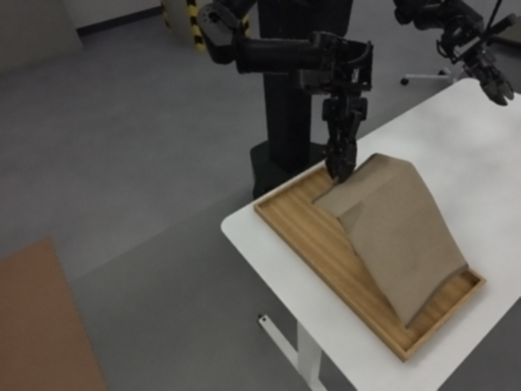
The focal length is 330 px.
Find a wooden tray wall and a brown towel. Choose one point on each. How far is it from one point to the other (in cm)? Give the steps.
Wooden tray wall: at (396, 349), depth ~ 62.4 cm
Brown towel: at (391, 207), depth ~ 65.4 cm
Offset in the image plane ~ 26.7 cm
Depth offset = 65.4 - 62.4 = 3.0 cm
Straight-line distance = sqrt(offset in the image plane**2 + depth offset**2) = sqrt(26.7**2 + 3.0**2) = 26.9 cm
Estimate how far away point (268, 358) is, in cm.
139.7
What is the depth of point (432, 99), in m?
1.245
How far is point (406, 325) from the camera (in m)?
0.629
